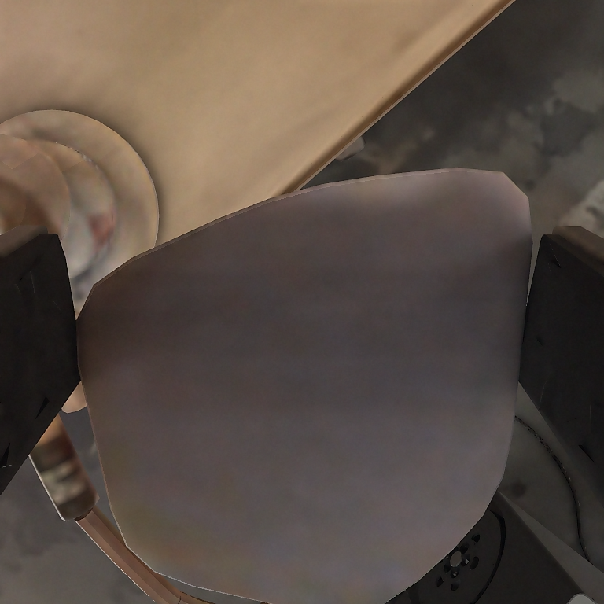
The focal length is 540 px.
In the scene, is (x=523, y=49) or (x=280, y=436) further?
(x=523, y=49)

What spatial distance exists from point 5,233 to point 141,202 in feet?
0.824

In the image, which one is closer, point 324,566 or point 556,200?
point 324,566

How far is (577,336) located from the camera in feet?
0.217

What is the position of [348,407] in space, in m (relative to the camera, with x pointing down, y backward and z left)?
(0.017, -0.085, -0.007)

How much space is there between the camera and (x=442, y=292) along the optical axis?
8.0 cm

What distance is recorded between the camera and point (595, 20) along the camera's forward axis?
34.06 inches

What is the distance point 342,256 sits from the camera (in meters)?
0.079

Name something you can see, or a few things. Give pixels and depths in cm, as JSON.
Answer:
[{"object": "dark cord", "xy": [577, 517], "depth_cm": 92.8}]

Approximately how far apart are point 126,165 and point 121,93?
0.047 m

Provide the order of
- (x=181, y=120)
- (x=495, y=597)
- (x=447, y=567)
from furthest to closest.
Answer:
(x=447, y=567)
(x=495, y=597)
(x=181, y=120)

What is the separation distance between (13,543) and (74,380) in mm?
1058

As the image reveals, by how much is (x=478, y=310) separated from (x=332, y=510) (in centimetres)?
4.0

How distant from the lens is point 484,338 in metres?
0.082

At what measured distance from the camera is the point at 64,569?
3.086ft

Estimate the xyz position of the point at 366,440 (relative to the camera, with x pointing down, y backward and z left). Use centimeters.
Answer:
(2.2, -8.6, -1.0)

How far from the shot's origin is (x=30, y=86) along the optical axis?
0.321m

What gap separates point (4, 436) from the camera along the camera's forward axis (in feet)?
0.205
